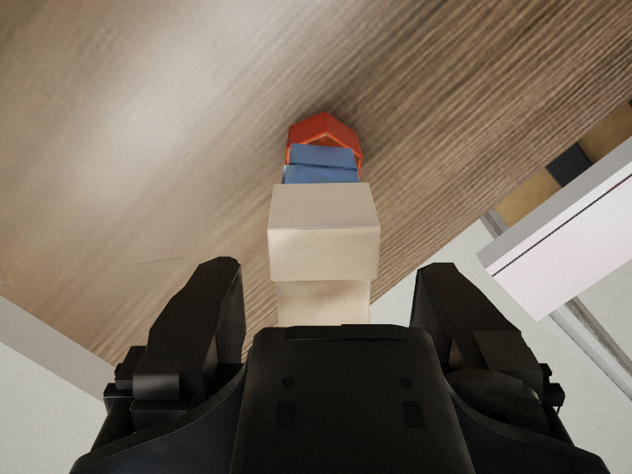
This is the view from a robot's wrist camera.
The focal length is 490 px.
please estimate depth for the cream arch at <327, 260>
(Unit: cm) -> Roughly 12.5 centimeters
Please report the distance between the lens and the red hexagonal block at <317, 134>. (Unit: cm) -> Roughly 22.8 centimeters
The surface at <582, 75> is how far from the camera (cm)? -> Roughly 25.5 centimeters
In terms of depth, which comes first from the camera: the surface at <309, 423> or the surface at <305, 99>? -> The surface at <309, 423>
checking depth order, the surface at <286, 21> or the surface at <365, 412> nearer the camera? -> The surface at <365, 412>
